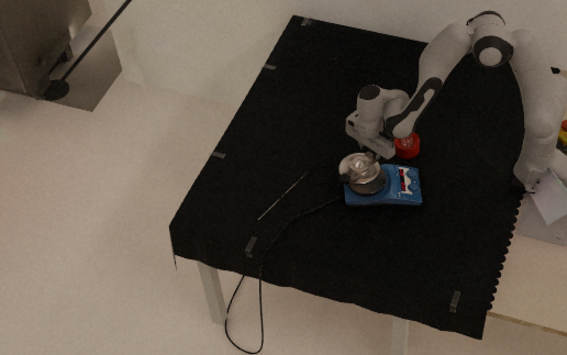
| pixel 257,179 distance from lens | 3.37 m |
| pixel 484,108 distance from lens | 3.52 m |
| the light grey rectangular panel at pixel 549,198 distance from lens | 3.13 m |
| the silver metal heating block at pixel 366,164 distance from lens | 3.22 m |
| pixel 252,179 distance from lens | 3.37 m |
| the blue hotplate stirrer at pixel 402,185 distance from lens | 3.23 m |
